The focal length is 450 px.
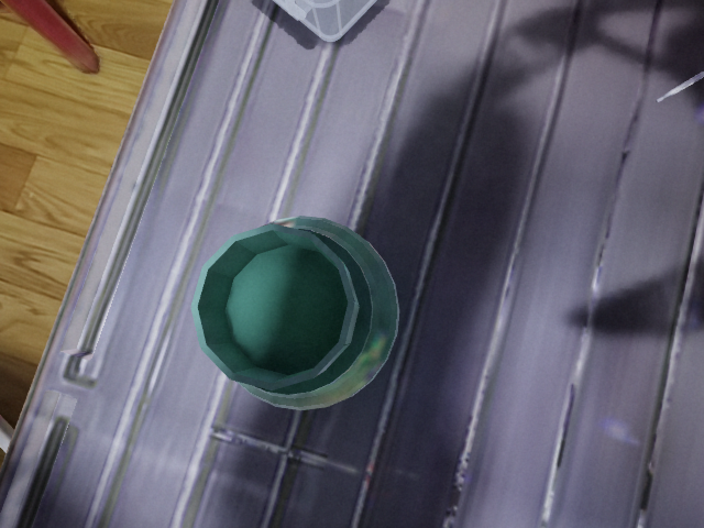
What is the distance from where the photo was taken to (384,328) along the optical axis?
0.378ft

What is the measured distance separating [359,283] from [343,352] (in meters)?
0.017

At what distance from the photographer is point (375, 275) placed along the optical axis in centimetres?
11.6

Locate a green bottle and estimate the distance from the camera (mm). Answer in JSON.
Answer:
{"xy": [263, 307], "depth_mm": 111}

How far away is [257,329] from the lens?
0.111 m

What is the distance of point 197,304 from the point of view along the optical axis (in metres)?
0.095

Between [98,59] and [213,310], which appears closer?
[213,310]

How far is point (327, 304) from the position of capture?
0.362 feet

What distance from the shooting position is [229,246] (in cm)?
9.6

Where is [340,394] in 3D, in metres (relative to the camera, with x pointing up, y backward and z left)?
(-0.033, -0.115, 0.003)

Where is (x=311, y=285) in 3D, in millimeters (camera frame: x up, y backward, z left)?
(-5, -111, 10)

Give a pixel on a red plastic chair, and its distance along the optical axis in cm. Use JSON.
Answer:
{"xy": [31, 10], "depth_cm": 75.7}

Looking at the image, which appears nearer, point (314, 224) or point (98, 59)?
point (314, 224)

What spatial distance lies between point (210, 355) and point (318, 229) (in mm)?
42

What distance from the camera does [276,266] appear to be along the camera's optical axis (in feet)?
0.369

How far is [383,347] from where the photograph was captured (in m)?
0.116

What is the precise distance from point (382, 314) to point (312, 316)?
0.058 ft

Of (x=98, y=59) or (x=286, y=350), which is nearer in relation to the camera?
(x=286, y=350)
